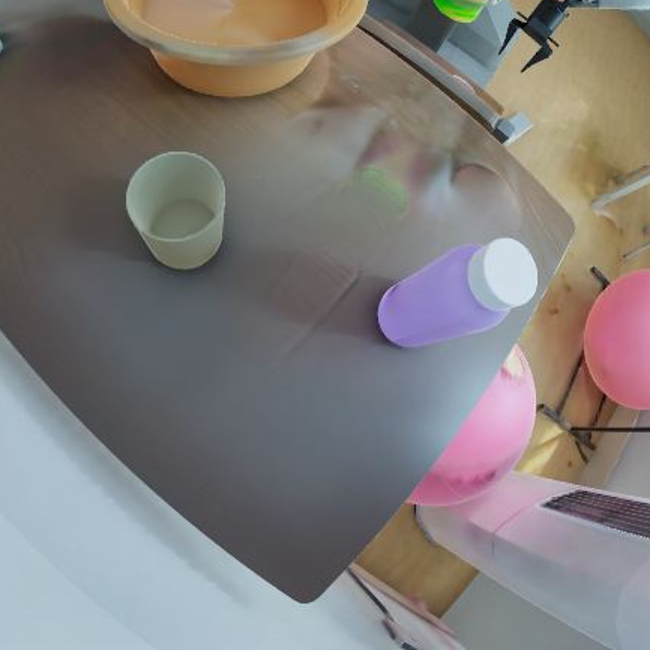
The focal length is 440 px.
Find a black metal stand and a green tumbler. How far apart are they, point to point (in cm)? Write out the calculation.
Black metal stand: pixel (548, 413), depth: about 122.1 cm
Green tumbler: pixel (192, 204), depth: about 44.4 cm
Gap in the image plane: about 108.9 cm
Depth gap = 122.1 - 44.4 = 77.7 cm
Straight-line distance = sqrt(gap in the image plane^2 + depth gap^2) = sqrt(108.9^2 + 77.7^2) = 133.8 cm
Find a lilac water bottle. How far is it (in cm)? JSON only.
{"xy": [425, 300], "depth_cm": 33.2}
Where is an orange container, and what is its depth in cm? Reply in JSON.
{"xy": [269, 3], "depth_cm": 46.6}
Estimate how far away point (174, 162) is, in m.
0.369
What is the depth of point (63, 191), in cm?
43.9
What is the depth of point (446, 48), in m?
1.224
